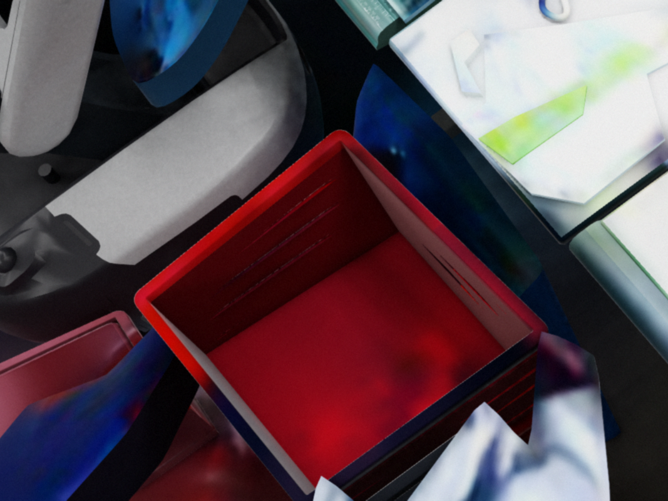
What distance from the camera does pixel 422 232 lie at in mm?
2108

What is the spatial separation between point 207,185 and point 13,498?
594 millimetres

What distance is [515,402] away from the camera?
6.838ft

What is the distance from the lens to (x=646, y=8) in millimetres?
1894

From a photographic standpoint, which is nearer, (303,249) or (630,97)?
(630,97)

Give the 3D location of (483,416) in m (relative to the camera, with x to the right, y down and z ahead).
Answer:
(0.189, 0.211, 1.887)

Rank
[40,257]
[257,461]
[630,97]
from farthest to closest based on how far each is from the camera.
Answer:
[257,461]
[40,257]
[630,97]

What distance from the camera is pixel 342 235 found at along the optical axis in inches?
89.05

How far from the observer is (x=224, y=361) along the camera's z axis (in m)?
2.301

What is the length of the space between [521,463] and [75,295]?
0.895 metres

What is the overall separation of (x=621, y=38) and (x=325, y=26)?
1073 mm

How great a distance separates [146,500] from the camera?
2.574m

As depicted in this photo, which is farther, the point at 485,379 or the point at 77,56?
the point at 77,56

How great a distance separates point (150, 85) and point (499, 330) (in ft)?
2.210

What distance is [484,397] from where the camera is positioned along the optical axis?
2.007 meters

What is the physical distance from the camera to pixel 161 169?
2417mm

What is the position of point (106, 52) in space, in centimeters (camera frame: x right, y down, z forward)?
(-41.1, -35.8, 268.1)
